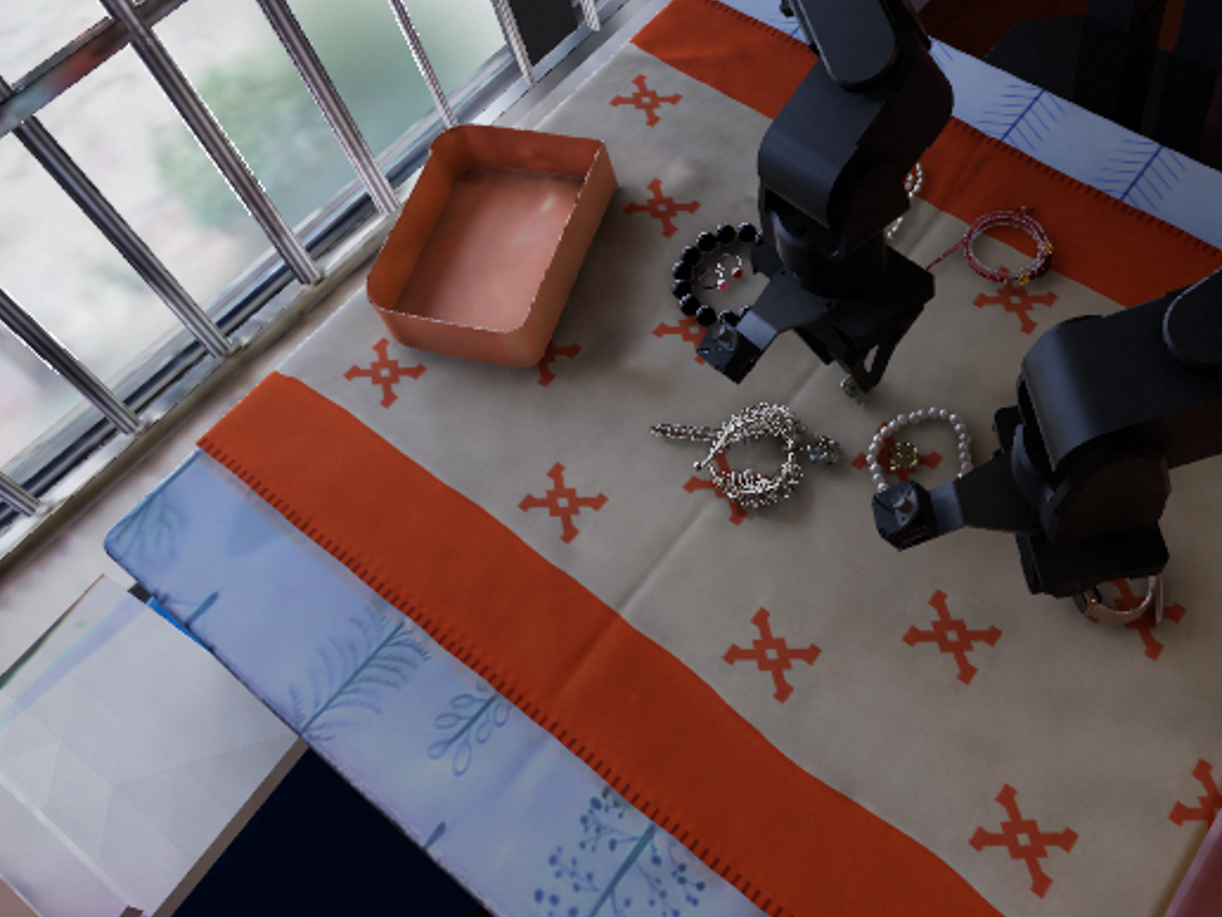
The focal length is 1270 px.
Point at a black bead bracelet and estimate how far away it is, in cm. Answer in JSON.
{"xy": [723, 235], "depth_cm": 94.4}
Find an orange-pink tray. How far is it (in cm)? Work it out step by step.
Pixel: (455, 285)
Opposite edges: (439, 353), (535, 130)
Size in the image = sqrt((535 - 439)^2 + (353 - 130)^2) = 243 px
True size ≈ 18.8 cm
Distance from the camera = focal length * true size / size in the image = 1270 * 18.8 / 243 = 98.3 cm
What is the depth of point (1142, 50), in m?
1.298
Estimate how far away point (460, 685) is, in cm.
79.0
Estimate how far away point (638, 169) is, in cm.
100.5
